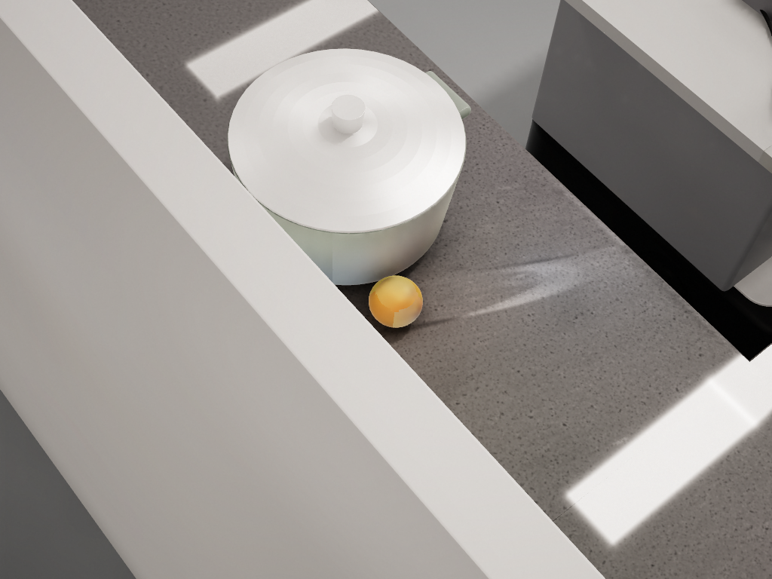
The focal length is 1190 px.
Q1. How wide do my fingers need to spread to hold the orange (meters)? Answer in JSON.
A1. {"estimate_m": 0.06}

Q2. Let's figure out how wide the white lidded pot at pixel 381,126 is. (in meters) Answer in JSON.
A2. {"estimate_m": 0.26}

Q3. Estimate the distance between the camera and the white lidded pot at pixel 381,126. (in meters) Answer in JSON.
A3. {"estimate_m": 1.28}

